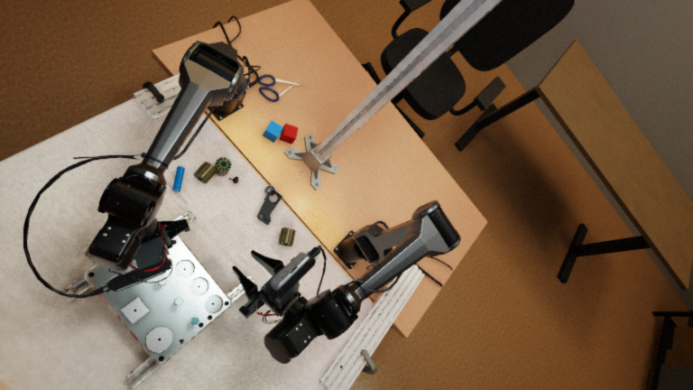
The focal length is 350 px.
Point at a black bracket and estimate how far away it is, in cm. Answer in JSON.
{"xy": [269, 208], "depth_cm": 96.7}
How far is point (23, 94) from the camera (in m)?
1.414
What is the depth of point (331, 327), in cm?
58.1
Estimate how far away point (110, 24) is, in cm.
165.1
